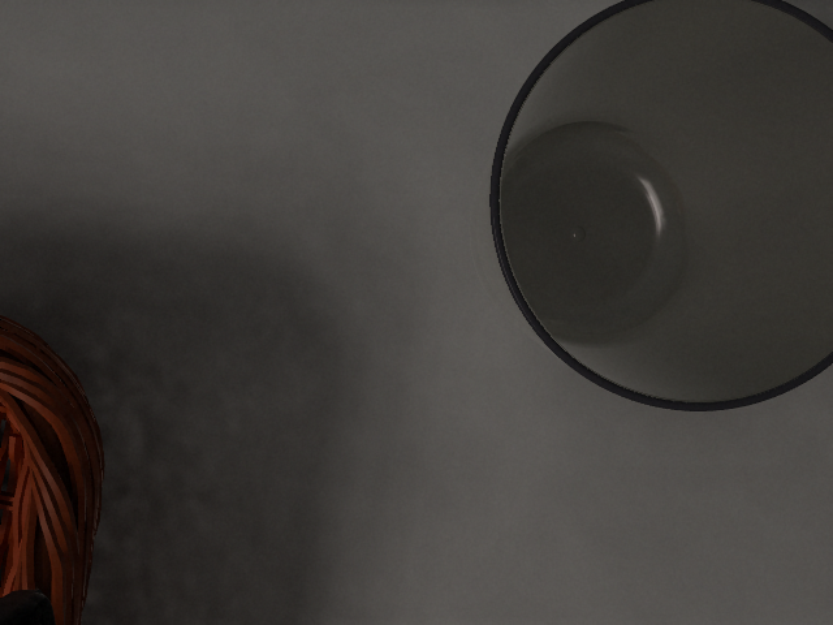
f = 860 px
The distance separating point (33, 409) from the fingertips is 10cm.
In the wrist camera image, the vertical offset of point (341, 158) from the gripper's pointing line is 5cm up.
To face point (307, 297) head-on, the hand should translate 3cm to the left and 1cm up.
